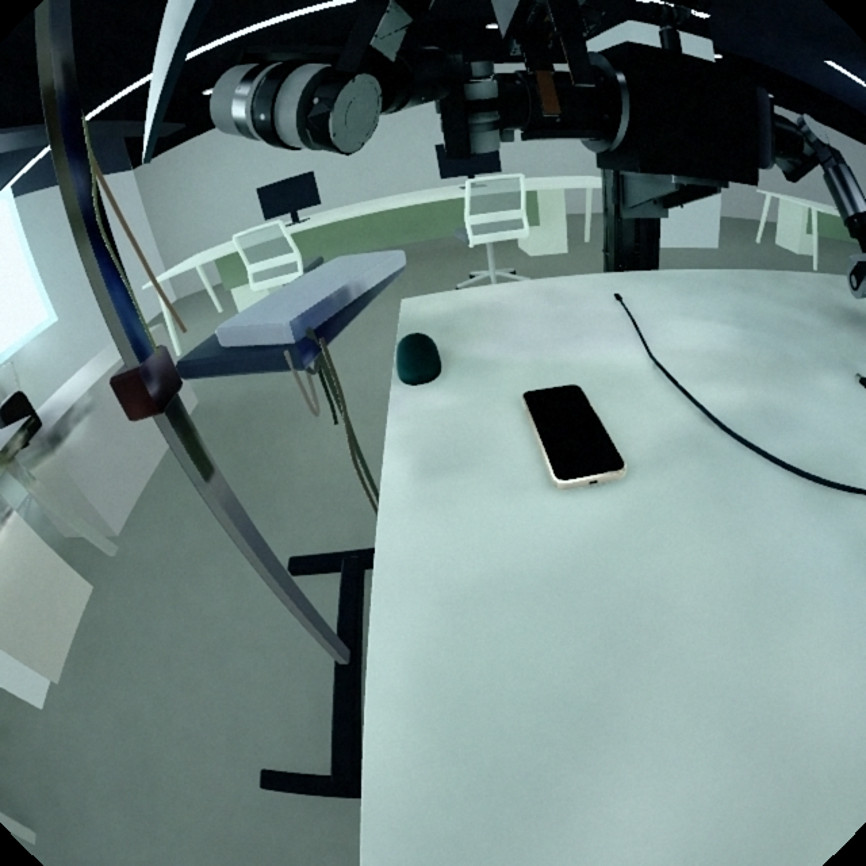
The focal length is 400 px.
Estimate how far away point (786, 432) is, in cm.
33.7
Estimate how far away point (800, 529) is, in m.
0.25
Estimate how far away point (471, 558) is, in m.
0.31
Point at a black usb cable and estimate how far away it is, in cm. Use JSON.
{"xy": [727, 429], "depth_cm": 35.5}
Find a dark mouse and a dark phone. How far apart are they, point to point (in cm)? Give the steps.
Dark mouse: at (409, 357), depth ≈ 53.3 cm
Dark phone: at (559, 417), depth ≈ 40.9 cm
Difference in the image plane ≈ 18.6 cm
Depth difference = 53.3 − 40.9 = 12.4 cm
Total distance = √(difference in the image plane² + depth difference²) = √(18.6² + 12.4²) = 22.4 cm
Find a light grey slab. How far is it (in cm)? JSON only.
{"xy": [343, 272], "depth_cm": 50.8}
